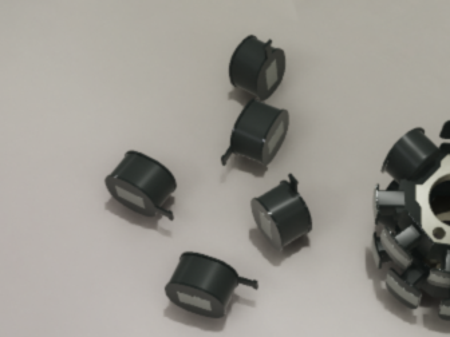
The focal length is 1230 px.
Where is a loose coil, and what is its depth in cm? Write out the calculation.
Position in the image: (281, 215)
Edge pixels: (269, 190), (298, 237)
Apparent span = √((298 − 269)² + (237 − 190)²) = 55 px
Real span ≈ 3.0 cm
Depth = focal length × real span ÷ apparent span = 1230 × 3.0 ÷ 55 = 67.1 cm
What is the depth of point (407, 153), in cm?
62.1
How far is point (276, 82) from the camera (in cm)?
72.1
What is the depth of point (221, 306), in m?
0.624
